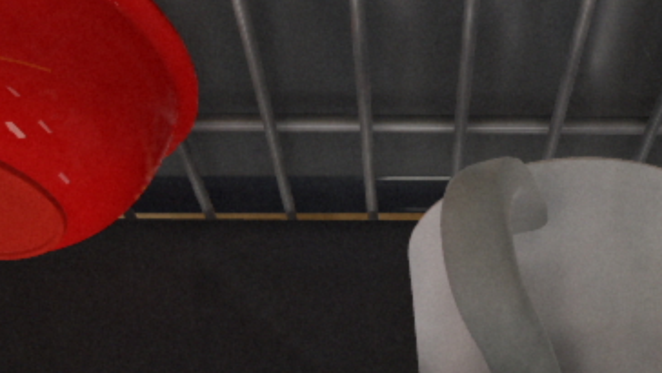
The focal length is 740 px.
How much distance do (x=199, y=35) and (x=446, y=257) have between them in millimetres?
146

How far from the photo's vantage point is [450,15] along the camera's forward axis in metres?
0.22

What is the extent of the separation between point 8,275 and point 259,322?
0.09 metres

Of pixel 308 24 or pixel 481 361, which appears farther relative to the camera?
pixel 308 24

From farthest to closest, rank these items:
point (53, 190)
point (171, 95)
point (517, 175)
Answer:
point (171, 95) > point (53, 190) > point (517, 175)

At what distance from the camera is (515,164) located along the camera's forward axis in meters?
0.12

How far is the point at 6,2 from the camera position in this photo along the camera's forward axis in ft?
0.58

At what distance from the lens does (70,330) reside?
9.76 inches

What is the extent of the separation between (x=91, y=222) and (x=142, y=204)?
0.277ft

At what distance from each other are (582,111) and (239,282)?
0.425 feet

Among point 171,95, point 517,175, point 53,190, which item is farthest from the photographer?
point 171,95

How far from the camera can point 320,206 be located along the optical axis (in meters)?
0.28

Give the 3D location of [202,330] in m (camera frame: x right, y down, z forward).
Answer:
(-0.041, 0.047, 0.244)

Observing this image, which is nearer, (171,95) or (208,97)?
(171,95)

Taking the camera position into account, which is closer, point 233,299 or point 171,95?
point 171,95

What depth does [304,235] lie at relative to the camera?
0.26m

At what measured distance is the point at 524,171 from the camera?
129 millimetres

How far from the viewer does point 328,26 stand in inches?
8.91

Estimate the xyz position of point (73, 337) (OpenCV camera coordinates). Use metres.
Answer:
(-0.082, 0.049, 0.246)

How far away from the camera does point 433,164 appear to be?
0.891ft

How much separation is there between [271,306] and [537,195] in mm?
131

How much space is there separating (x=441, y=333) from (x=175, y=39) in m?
0.11

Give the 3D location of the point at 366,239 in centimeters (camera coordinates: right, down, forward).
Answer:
(1.3, 1.9, 26.0)
